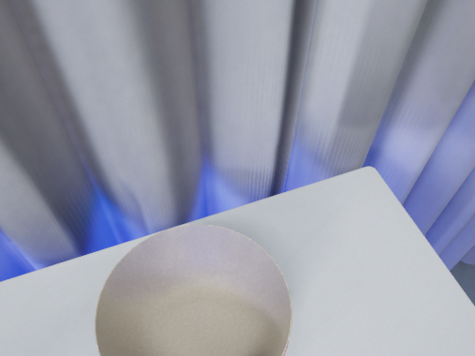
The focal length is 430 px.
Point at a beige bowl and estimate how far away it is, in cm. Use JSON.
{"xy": [230, 326], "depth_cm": 38.1}
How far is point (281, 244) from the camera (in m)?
0.473
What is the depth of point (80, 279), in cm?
44.5
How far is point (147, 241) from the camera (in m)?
0.353
